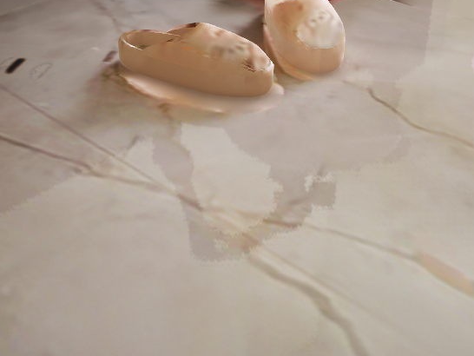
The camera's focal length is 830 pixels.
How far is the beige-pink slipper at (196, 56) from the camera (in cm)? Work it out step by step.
Actual size: about 9.8 cm
Edge pixels: (187, 88), (206, 23)
Size in the image = sqrt((206 - 187)^2 + (88 - 23)^2) = 68 px
Depth = focal length * actual size / size in the image = 830 * 9.8 / 68 = 119.6 cm
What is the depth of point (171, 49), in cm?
118.6
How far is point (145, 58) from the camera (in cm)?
121.4
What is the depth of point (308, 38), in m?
1.232
